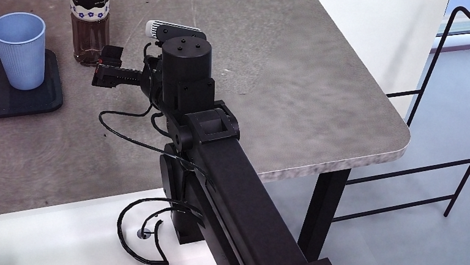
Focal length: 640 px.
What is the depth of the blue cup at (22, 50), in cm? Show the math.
Physical size ≈ 12.5 cm
Opposite edges: (22, 12), (22, 90)
Size in pixels = 90 − 12 = 78 px
Distance = focal length × physical size ÷ size in pixels = 640 × 12.5 ÷ 78 = 102.6 cm
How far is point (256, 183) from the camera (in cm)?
69.9
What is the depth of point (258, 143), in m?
1.042
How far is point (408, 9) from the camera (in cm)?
193.7
